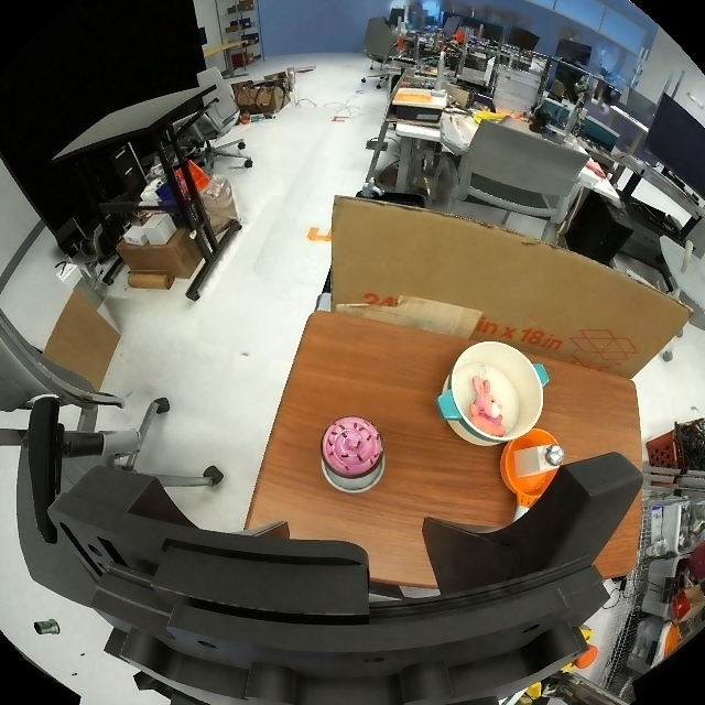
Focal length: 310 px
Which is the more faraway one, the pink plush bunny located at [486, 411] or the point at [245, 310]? The point at [245, 310]
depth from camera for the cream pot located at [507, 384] 39.8 cm
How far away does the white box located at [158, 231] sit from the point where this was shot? 117.9 cm
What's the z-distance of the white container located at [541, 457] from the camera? 29.3 cm
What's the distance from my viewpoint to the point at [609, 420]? 37.1 cm
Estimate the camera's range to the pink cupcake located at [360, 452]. 21.0 cm
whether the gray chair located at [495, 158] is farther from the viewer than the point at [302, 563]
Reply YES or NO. YES
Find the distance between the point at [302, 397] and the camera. 39.3 cm
